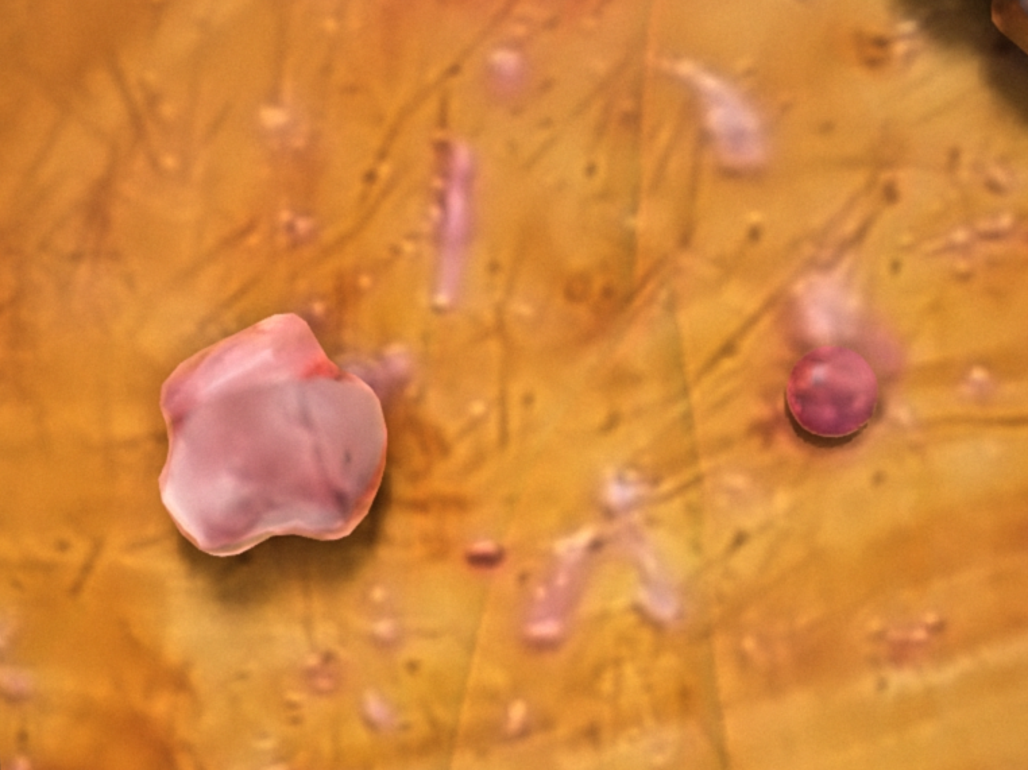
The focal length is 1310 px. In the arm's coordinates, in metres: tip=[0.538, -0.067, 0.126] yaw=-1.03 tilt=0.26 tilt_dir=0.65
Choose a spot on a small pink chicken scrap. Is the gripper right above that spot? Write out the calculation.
Small pink chicken scrap: at (282, 403)
Going straight down, the gripper lands at: (578, 499)
Error right in the picture ≈ -0.038 m
Error up in the picture ≈ 0.014 m
Picture right, in the arm's axes = (cos(yaw), sin(yaw)) = (cos(-1.03), sin(-1.03)) = (0.515, -0.857)
Picture up, in the arm's axes = (-sin(yaw), cos(yaw)) = (0.857, 0.515)
Move = error right × picture right + error up × picture up = -0.038 × (0.515, -0.857) + 0.014 × (0.857, 0.515) = (-0.008, 0.040) m
Goal = tip + move = (0.538, -0.067) + (-0.008, 0.040) = (0.530, -0.027) m
Length of the move = √((-0.008)² + 0.040²) = 0.041 m
Lined up (within 0.02 m)? 0.041 ≥ 0.02, so no
